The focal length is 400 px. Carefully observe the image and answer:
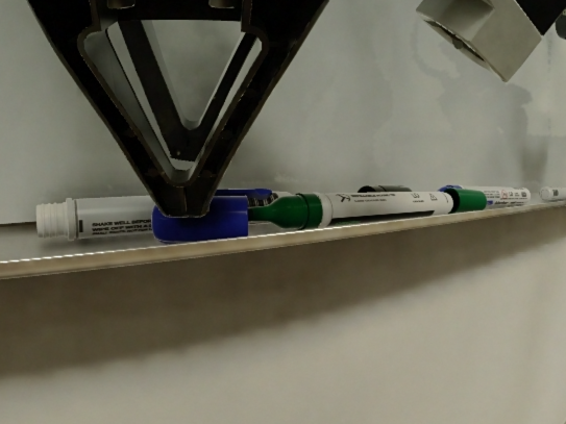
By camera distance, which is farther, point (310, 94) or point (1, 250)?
point (310, 94)

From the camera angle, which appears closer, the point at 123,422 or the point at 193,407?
the point at 123,422

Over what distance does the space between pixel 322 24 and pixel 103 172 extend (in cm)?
13.4

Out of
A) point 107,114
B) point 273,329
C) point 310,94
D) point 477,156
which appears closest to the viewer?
point 107,114

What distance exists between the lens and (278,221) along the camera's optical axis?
15.4 centimetres

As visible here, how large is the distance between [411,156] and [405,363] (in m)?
0.20

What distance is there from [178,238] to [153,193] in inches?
0.85

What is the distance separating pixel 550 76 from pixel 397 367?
0.38 m

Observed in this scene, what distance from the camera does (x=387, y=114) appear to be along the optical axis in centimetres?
23.1

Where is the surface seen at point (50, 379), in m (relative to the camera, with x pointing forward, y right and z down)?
(0.169, -0.122, 0.085)

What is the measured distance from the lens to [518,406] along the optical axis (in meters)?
0.57

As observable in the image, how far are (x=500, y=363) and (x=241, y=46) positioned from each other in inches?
21.29

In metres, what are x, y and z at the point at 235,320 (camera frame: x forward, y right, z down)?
(0.227, -0.029, 0.063)

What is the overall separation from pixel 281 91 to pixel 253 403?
19.4cm

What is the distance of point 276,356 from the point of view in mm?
248

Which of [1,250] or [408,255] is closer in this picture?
[1,250]

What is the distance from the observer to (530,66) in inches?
13.57

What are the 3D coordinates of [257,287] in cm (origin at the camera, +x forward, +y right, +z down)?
(23.3, -1.5, 4.4)

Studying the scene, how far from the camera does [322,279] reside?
0.854 ft

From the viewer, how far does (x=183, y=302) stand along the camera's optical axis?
20.8 cm

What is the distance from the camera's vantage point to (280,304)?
0.24 metres

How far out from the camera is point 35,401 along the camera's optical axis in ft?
0.54

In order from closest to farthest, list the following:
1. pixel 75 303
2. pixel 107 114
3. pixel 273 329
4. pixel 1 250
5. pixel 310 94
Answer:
pixel 107 114
pixel 1 250
pixel 75 303
pixel 310 94
pixel 273 329
